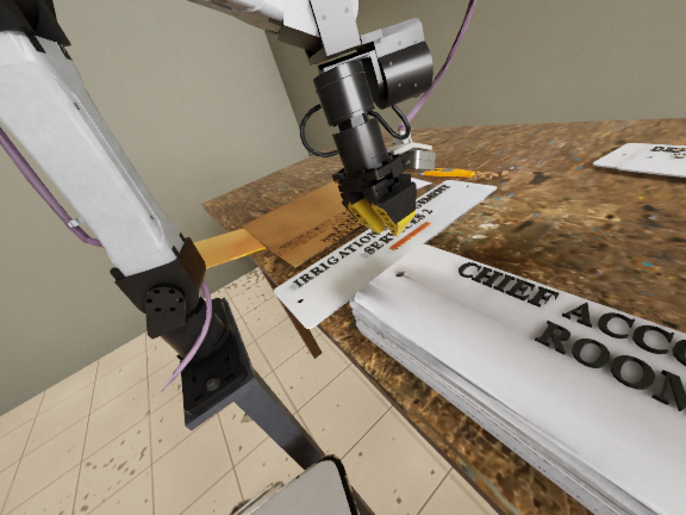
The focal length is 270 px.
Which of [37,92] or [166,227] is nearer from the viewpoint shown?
[37,92]

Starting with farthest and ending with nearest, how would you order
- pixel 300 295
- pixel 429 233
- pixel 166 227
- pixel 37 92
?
pixel 429 233, pixel 300 295, pixel 166 227, pixel 37 92

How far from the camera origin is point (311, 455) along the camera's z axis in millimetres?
586

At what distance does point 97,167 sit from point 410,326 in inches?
12.43

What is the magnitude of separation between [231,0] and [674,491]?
0.430 m

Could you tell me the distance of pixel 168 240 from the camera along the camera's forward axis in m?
0.309

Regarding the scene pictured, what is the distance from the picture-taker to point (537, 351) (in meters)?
0.195

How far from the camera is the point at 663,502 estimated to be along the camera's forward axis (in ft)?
0.387

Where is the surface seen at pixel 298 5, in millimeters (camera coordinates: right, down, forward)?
(-35, -214, 234)

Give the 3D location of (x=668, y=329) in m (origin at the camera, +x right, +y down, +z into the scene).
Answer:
(0.242, 0.053, 0.175)

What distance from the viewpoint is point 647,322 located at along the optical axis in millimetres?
184

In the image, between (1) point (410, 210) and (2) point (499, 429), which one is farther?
(1) point (410, 210)

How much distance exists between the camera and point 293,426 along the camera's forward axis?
0.524 m

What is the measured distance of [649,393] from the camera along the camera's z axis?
5.96 inches

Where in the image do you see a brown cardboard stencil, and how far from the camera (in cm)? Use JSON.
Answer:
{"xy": [304, 236], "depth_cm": 59.0}

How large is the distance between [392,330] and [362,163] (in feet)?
0.616

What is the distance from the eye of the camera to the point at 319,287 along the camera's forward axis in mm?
433

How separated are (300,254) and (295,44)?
12.83 inches

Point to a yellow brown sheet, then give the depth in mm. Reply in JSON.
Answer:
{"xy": [225, 247], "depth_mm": 676}
